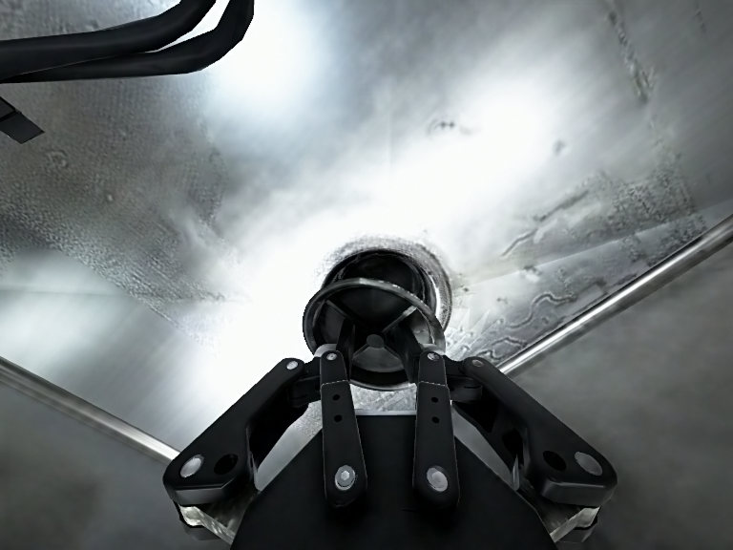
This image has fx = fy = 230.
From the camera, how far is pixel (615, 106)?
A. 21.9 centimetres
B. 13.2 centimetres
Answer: B.
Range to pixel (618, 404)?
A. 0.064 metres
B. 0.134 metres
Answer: B.
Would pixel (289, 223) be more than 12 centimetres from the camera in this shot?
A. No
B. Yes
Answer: B.
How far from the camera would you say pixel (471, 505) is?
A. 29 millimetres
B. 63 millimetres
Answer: B.
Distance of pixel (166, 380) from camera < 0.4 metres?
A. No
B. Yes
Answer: B.
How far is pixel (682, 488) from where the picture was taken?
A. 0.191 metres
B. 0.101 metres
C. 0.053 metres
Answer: B.
